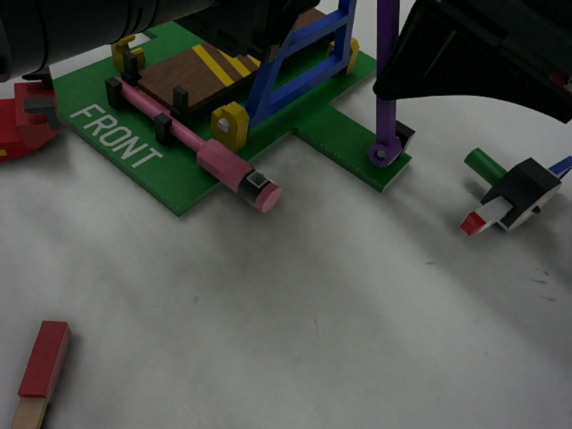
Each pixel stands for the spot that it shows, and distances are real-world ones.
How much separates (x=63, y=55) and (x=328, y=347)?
197 millimetres

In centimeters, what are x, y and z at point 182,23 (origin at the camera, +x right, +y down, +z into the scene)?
(-5.6, -10.3, 23.9)

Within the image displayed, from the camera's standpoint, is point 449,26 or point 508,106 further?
point 508,106

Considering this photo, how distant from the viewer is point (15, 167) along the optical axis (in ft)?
0.976

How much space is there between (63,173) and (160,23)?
0.540 ft

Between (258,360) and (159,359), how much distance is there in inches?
2.11

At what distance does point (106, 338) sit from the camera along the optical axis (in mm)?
239

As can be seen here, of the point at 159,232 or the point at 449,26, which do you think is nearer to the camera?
the point at 449,26

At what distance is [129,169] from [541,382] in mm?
295

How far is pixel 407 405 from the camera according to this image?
9.66 inches

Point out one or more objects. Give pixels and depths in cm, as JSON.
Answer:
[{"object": "purple bar", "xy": [384, 111], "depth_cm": 31.4}, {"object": "green cylinder", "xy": [495, 170], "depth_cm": 33.8}, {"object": "trestle", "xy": [284, 95], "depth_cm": 34.4}, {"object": "black hexagonal block", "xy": [526, 180], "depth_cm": 31.2}, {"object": "red block", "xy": [30, 401], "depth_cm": 20.6}, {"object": "brake shaft", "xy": [216, 164], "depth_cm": 29.7}]

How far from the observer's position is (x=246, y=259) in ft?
0.936

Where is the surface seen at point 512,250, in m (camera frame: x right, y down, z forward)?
(0.169, 0.027, 0.332)

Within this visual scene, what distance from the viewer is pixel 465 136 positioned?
41.0 centimetres

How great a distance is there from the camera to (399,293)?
0.290 meters

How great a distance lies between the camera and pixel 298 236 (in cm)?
30.4

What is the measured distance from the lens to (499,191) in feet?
1.048

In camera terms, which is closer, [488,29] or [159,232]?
[488,29]
